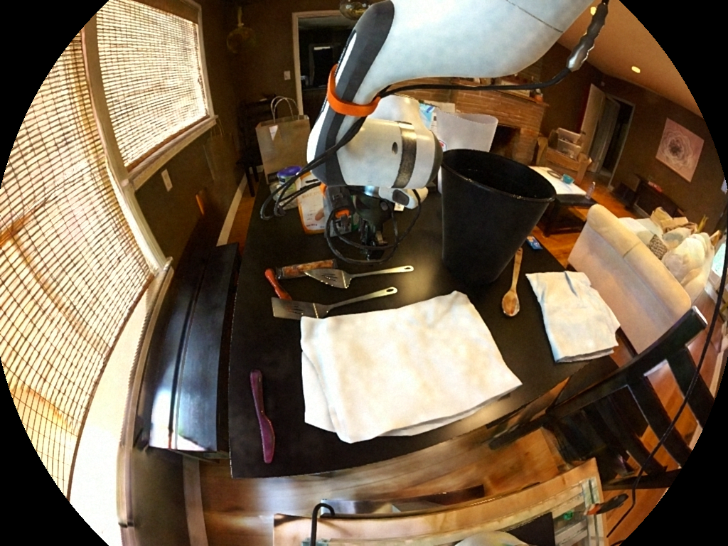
distant one of the white towel seen at [439, 362], the brown paper bag seen at [288, 140] = brown paper bag
camera range to the black trash bin seen at [487, 200] (inches) = 16
less depth (the purple plastic knife seen at [269, 436] vs the metal slotted spatula seen at [340, 278]) = purple plastic knife
nearer item, pixel [277, 482] vs pixel [329, 279] = pixel [329, 279]
distance camera to pixel [388, 143] (inches) = 11
